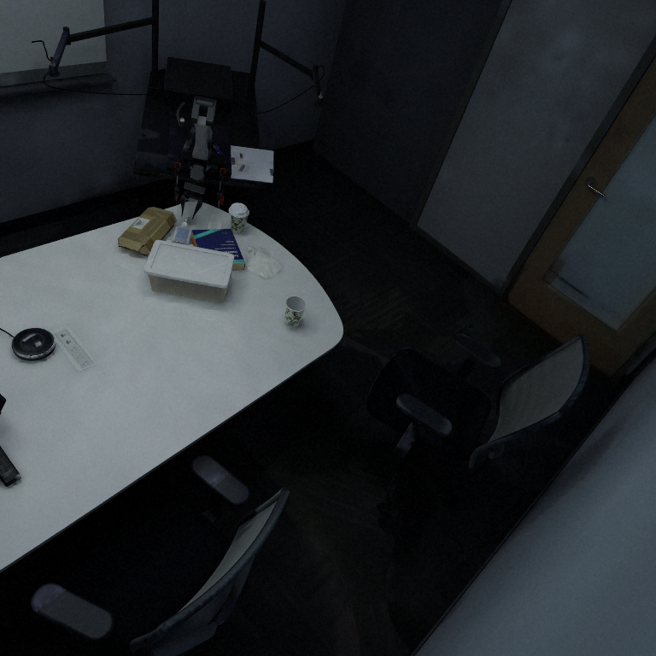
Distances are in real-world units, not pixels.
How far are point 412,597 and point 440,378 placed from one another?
954 mm

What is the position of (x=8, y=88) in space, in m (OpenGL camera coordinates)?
(-1.561, 1.172, -2.770)

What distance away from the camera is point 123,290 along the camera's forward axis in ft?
7.459

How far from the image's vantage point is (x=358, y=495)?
106.47 inches

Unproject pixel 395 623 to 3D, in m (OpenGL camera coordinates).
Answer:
(0.282, -1.228, -2.349)

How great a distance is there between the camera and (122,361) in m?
2.045

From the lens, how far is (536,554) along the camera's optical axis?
1.609 m

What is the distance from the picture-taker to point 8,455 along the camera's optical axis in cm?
172.2

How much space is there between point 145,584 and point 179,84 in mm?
2471

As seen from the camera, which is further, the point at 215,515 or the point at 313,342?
the point at 313,342

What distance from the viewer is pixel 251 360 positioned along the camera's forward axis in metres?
2.186

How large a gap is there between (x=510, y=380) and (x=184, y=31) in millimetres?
2639

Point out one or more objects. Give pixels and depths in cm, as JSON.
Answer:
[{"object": "black round conference puck", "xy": [22, 343], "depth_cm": 195.6}, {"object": "brown cardboard box", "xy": [153, 218], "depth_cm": 252.4}, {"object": "chair", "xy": [156, 565], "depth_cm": 186.0}, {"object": "white napkin", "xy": [267, 265], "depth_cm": 256.5}, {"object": "open paper cup", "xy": [291, 314], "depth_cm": 228.4}]

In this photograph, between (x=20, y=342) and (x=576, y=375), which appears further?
(x=576, y=375)

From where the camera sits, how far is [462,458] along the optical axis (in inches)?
93.24

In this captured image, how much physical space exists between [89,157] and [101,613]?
2.660 meters

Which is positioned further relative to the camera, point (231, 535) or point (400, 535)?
point (400, 535)

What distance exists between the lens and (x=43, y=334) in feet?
6.577
